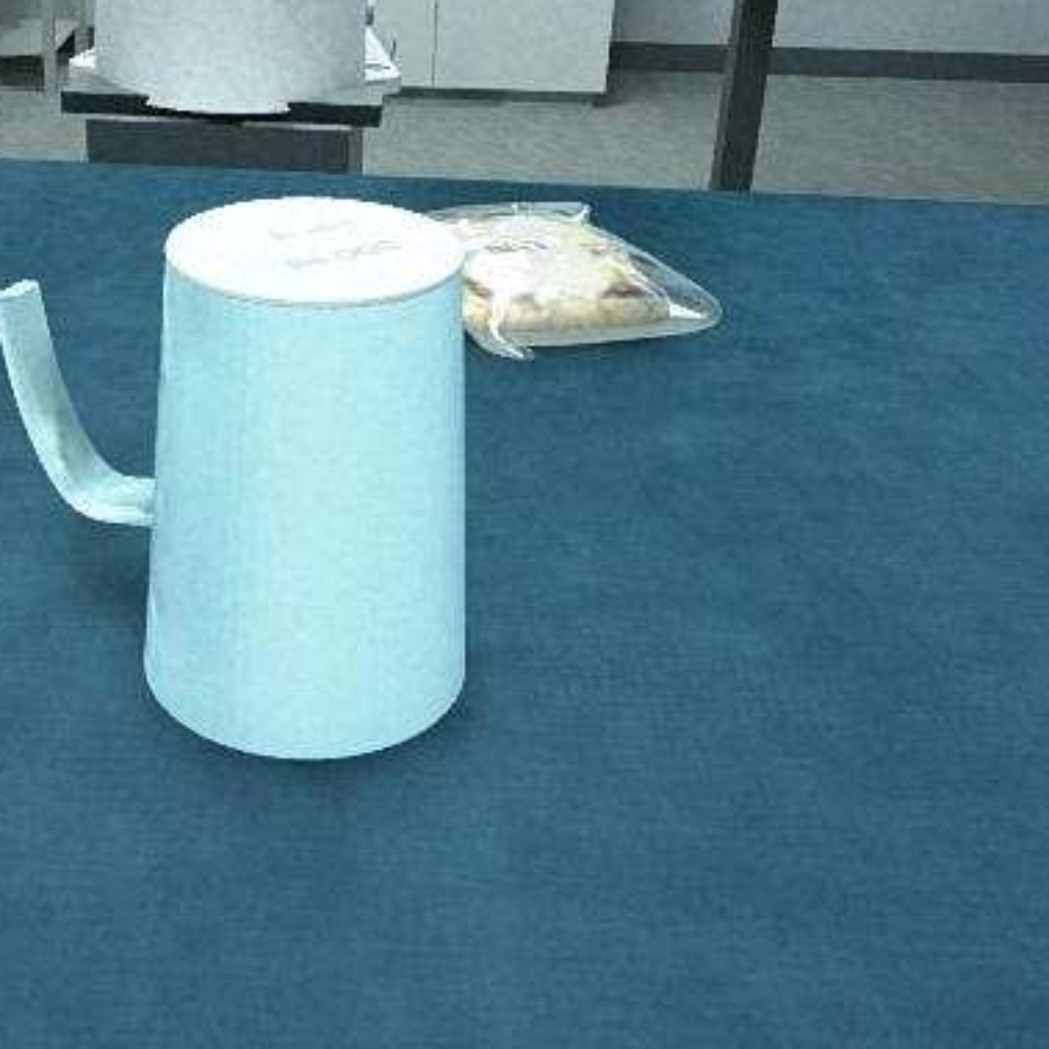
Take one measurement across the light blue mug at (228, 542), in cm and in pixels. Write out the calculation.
Real span ≈ 11.8 cm
Edge pixels: (228, 205), (228, 747)
Apparent span = 747 − 205 = 542 px
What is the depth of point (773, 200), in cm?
70.7
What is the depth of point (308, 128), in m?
0.81
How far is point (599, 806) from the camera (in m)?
0.32
